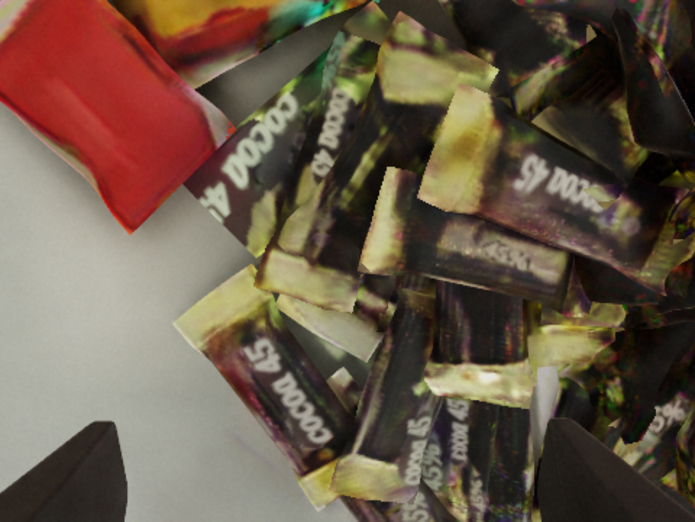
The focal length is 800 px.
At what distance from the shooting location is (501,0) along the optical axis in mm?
174

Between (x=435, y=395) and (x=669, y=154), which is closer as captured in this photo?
(x=669, y=154)

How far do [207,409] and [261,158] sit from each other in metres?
0.072

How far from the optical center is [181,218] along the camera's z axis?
0.207m

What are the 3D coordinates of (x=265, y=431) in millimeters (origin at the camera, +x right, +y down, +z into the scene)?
(-22, 46, 216)

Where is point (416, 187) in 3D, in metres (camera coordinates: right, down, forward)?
(0.016, -0.017, 0.186)

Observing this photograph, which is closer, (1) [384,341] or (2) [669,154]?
(2) [669,154]

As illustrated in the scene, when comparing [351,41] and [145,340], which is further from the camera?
[145,340]

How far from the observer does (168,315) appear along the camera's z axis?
0.697ft

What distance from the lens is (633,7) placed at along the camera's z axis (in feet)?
0.551

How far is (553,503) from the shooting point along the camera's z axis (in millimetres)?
105

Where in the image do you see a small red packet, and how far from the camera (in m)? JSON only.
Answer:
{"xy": [76, 113], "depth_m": 0.189}

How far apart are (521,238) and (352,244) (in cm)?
4.1

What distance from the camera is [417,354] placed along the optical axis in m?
0.210

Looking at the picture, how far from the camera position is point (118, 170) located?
0.193 metres

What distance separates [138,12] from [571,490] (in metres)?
0.150

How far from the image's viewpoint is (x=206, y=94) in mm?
201

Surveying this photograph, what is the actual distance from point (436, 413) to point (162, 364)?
7.5 cm
